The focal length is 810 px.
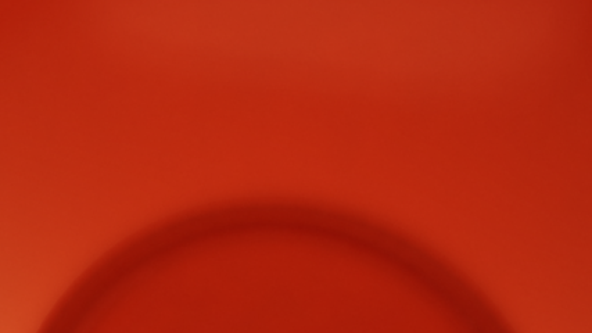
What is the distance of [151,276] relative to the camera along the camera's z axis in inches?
4.88

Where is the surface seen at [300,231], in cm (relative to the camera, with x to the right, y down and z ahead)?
(0.1, 1.0, 13.1)

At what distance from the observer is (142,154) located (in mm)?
111

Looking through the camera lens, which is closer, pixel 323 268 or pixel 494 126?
pixel 494 126

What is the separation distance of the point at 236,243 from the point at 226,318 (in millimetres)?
13

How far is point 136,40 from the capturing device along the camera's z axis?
94mm

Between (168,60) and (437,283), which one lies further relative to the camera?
(437,283)

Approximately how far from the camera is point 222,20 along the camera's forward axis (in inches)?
3.84

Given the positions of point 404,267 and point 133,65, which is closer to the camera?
point 133,65

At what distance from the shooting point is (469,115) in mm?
103

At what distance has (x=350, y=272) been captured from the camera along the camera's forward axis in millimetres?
127

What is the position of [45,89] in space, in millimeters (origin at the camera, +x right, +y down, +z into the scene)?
(-28, -9, 88)

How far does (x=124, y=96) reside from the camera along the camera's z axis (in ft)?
0.327

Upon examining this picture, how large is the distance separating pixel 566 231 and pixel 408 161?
0.024m

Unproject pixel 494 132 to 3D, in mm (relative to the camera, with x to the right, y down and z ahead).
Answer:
(24, -4, 102)

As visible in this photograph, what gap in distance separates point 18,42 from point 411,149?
0.056m

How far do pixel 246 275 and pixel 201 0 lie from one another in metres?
0.048

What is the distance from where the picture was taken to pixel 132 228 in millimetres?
122

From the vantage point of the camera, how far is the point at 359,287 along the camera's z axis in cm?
12.6

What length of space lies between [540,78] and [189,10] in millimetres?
41

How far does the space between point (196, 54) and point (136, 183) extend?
2.4 cm
